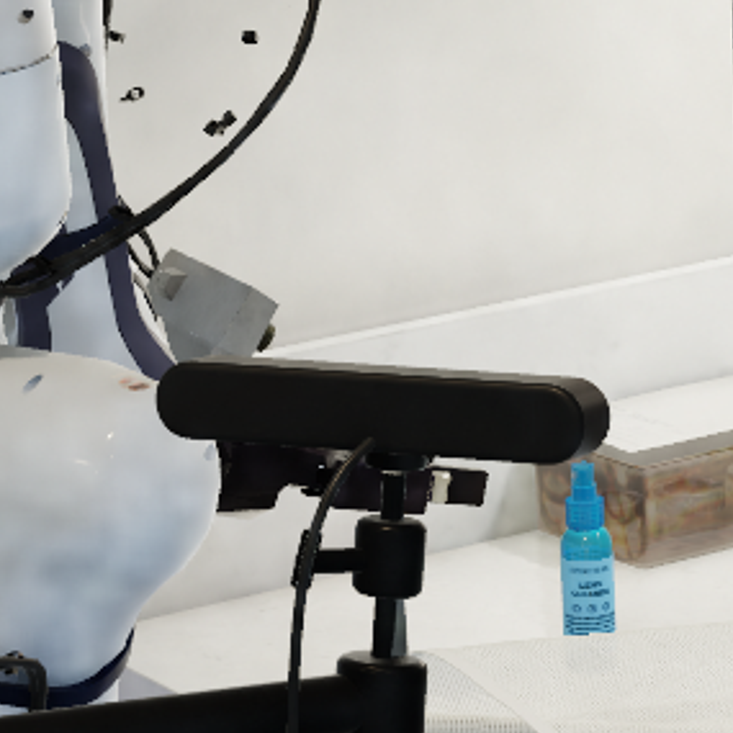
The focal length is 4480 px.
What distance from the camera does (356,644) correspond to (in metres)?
2.720

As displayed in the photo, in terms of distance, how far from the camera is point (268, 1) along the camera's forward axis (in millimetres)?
2777

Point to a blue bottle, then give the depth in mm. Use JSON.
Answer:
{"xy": [577, 551], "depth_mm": 2618}

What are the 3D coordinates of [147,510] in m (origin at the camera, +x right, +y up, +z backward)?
(-0.099, -0.065, -2.028)

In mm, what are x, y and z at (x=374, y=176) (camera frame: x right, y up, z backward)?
(5, 120, -2841)

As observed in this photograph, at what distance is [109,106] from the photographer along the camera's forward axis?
2732mm

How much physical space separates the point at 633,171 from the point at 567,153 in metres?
0.055

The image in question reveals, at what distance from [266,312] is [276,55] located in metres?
0.384

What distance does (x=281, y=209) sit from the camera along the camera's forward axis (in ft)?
9.218

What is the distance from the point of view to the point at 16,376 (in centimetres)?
206.3

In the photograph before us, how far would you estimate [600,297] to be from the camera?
292.7cm

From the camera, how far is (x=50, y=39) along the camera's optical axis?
2.051 meters

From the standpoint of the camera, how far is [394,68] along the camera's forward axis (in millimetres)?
2834
